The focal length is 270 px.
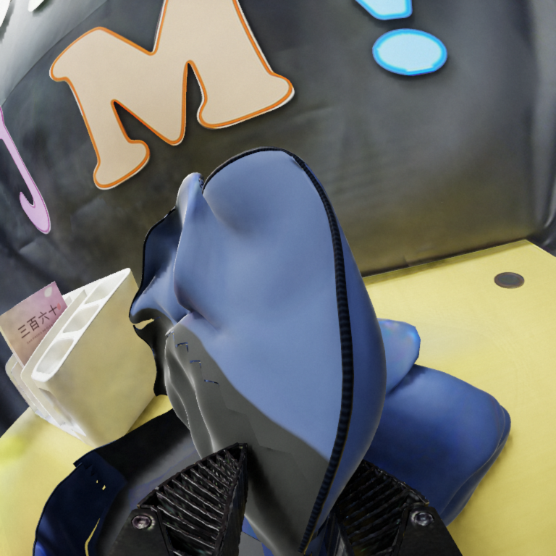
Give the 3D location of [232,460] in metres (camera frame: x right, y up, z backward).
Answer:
(-0.016, -0.062, -0.077)

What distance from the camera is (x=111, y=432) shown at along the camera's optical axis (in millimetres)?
285

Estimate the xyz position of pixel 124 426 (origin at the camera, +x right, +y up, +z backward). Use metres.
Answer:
(-0.223, -0.216, -0.308)

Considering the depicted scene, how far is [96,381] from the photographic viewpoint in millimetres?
289

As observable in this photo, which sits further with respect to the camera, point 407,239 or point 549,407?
point 407,239

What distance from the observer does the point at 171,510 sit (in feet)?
0.171

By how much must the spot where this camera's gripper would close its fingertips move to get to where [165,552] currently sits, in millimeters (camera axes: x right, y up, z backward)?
(-26, 14, 54)

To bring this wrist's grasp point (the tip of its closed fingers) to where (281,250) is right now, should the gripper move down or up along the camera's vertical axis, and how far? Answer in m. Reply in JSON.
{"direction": "up", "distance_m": 0.083}

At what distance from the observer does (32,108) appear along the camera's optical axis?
314 mm

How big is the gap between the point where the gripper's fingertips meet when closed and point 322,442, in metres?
0.038

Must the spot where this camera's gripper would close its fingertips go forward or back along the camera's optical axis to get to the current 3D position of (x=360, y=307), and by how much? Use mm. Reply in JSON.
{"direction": "back", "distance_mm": 36}

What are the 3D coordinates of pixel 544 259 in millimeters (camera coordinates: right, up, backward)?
(493, 34, -326)

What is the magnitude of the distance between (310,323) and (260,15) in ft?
1.561

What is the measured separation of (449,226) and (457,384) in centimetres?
36.0

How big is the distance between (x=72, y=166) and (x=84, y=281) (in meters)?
0.355

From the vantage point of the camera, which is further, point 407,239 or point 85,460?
point 407,239

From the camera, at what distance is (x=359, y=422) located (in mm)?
44

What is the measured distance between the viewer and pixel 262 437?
0.083 meters

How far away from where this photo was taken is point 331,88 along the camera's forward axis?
0.344 m

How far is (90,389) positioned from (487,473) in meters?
0.440

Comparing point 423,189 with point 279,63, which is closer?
point 279,63

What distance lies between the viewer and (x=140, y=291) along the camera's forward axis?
9.14 inches

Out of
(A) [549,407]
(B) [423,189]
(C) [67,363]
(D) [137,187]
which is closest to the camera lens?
(A) [549,407]

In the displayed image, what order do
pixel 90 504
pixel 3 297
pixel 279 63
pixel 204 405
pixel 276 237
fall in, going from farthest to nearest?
pixel 3 297, pixel 279 63, pixel 90 504, pixel 204 405, pixel 276 237

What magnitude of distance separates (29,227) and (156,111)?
1.767 ft

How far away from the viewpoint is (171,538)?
43 millimetres

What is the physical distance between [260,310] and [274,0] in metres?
0.491
